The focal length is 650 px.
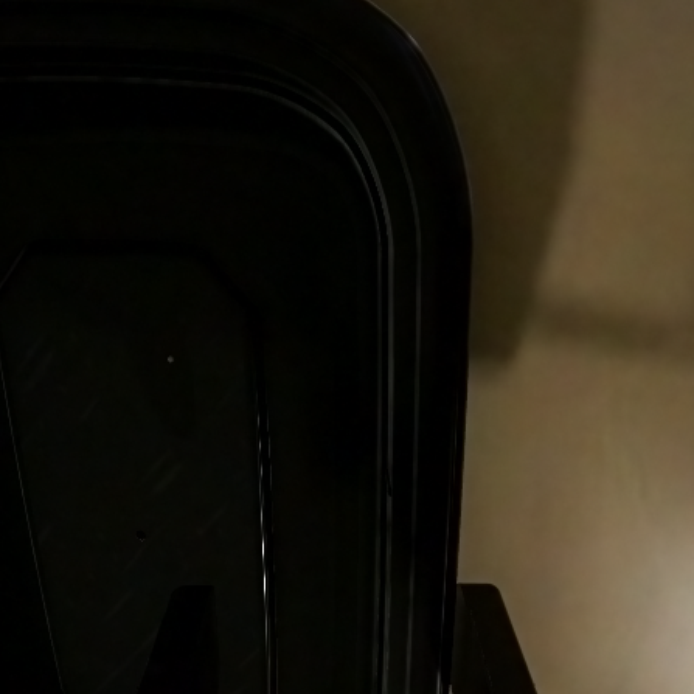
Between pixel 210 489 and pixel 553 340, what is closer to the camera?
pixel 553 340

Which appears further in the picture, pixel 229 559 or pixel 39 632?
pixel 39 632

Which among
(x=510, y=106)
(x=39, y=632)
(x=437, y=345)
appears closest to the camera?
(x=437, y=345)

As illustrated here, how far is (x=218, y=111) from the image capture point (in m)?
0.119

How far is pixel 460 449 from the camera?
9.2cm

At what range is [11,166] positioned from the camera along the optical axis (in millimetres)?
139

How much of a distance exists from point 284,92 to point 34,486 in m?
0.116

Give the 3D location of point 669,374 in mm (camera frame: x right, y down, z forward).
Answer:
(60, 6, 123)

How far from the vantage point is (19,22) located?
93 millimetres

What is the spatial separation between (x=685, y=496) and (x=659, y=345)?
32 mm

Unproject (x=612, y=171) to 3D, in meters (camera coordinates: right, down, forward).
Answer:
(0.046, -0.030, 0.117)

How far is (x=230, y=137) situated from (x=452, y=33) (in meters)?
0.044

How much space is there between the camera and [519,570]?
14.0 cm

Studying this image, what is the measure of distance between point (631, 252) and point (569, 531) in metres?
0.058

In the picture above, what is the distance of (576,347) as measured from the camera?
12.5 cm

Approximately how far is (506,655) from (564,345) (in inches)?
2.36

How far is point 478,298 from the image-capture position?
0.416 feet

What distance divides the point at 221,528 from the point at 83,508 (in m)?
0.036

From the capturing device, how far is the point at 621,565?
135mm

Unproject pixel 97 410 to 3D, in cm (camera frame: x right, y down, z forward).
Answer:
(-5.8, 1.5, 14.7)

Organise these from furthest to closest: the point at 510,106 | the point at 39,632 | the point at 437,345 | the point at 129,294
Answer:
the point at 39,632
the point at 129,294
the point at 510,106
the point at 437,345

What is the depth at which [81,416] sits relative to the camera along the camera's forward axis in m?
0.149
